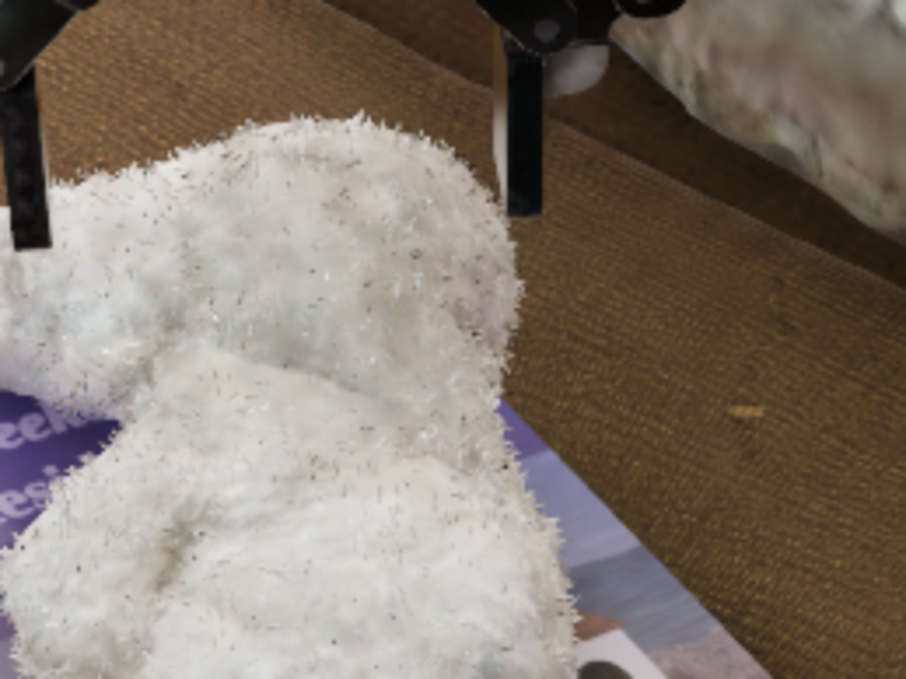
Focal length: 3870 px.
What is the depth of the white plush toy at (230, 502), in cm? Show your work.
Physical size ≈ 10.0 cm
Opposite edges: (0, 550), (503, 446)
Apparent size = √((503 − 0)² + (550 − 446)²) = 514 px
Depth = focal length × physical size / apparent size = 3870 × 10.0 / 514 = 75.3 cm
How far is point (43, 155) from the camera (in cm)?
71.3
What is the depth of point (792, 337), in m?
0.91
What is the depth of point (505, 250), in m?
0.80
